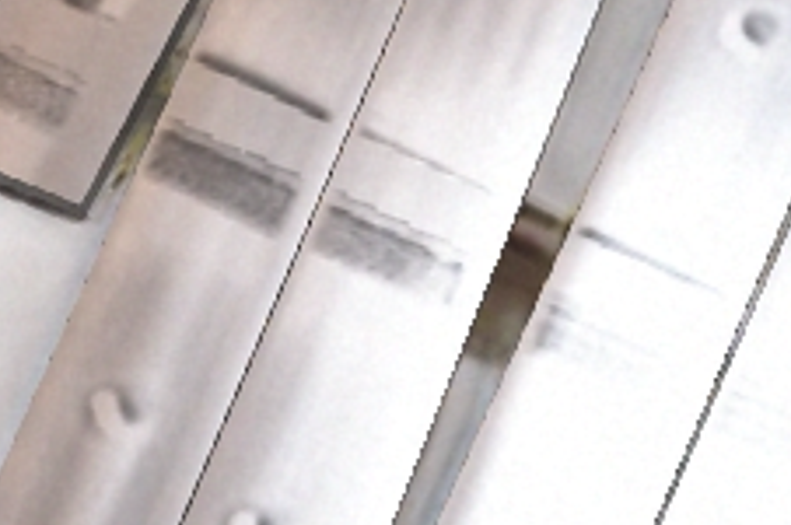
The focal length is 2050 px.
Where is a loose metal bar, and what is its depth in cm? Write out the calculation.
Pixel: (491, 99)
Edge pixels: (283, 287), (461, 359)
Size in pixels = √((461 - 283)² + (359 - 287)²) = 192 px
Real size ≈ 3.3 cm
Depth = focal length · real size / size in pixels = 2050 · 3.3 / 192 = 35.2 cm
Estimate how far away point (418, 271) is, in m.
0.353
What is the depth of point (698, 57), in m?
0.360
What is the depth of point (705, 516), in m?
0.337
